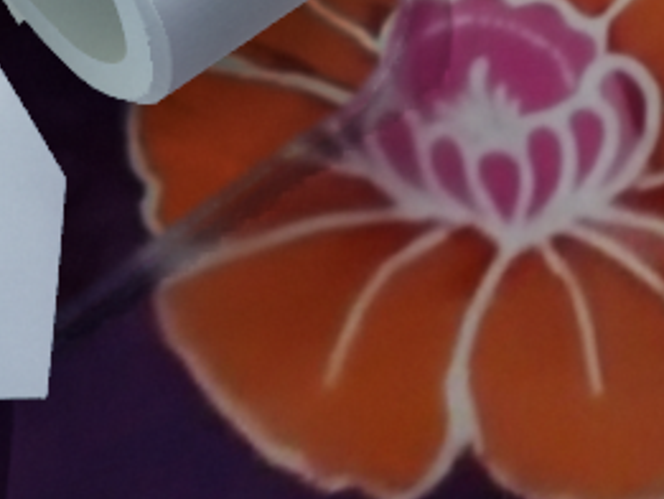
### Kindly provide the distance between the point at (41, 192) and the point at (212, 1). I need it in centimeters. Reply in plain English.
Approximately 5.6 centimeters.

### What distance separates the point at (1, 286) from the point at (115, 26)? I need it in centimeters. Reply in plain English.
Estimated: 7.9 centimeters.

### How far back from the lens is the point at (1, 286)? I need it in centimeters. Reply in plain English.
Around 61.3 centimeters.

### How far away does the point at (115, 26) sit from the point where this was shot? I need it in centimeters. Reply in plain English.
65.9 centimeters or so.

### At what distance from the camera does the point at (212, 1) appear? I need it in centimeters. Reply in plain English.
Roughly 62.2 centimeters.

